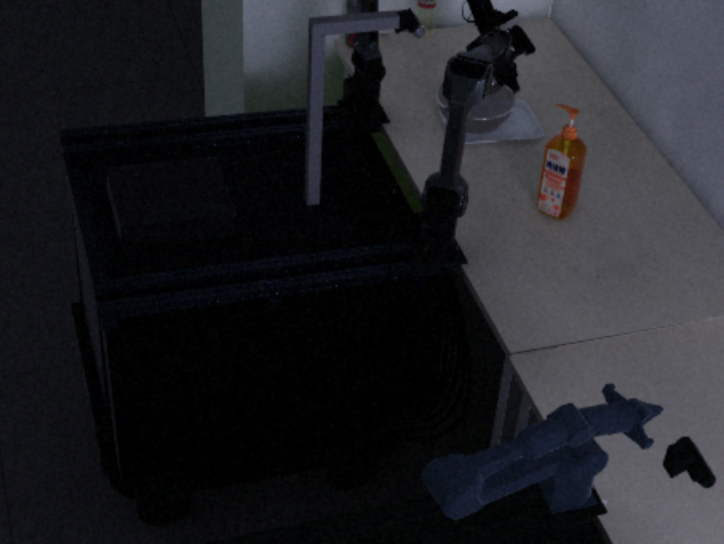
depth of the orange soap bottle at [558, 178]
Tell me briefly. In camera coordinates, the orange soap bottle at [558, 178] has a depth of 308 cm.
How far into the scene is the box at [202, 189], counting from the camera? Tell me briefly. The camera sees the box at [202, 189] at a depth of 304 cm.
What's the camera depth reading for pixel [360, 95]? Tell me briefly. From where the picture was taken, pixel [360, 95] is about 335 cm away.
Pixel [246, 220] — depth? Tell me briefly. Along the camera's viewing axis, pixel [246, 220] is 308 cm out.
distance camera pixel [178, 391]
Tell me briefly. The distance from the camera to pixel [178, 391] is 296 cm.
How far does the camera sit from pixel [379, 316]? Tell me briefly. Pixel [379, 316] is at a depth of 300 cm.
